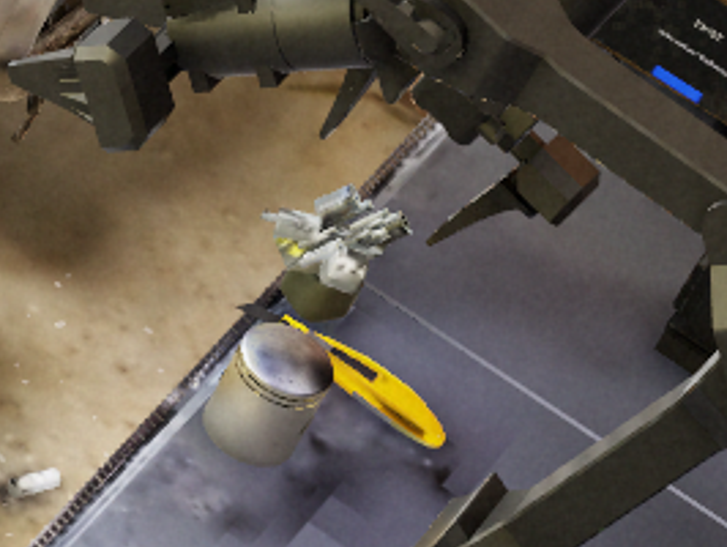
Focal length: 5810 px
**Can you tell me which is farther away, the yellow utility knife at pixel [422, 425] or the point at [474, 80]?**
The yellow utility knife at pixel [422, 425], I'd say.

**How far off is the point at [509, 113] from whoever took this picture?**
I'd estimate 3.37 m.

**What's the range from the camera to the silver piston at pixel [285, 406]?**
Looks like 3.37 m.

**How far from the camera would you say the point at [337, 233] is?**
3.50 m.

